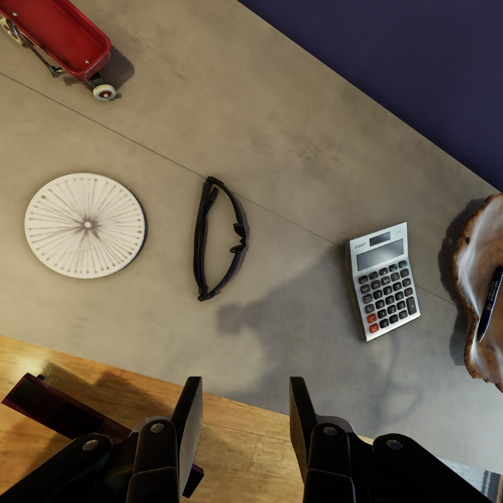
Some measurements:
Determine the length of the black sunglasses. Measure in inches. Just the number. 4.7
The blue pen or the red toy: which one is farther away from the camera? blue pen
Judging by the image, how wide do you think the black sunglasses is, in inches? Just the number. 2.3
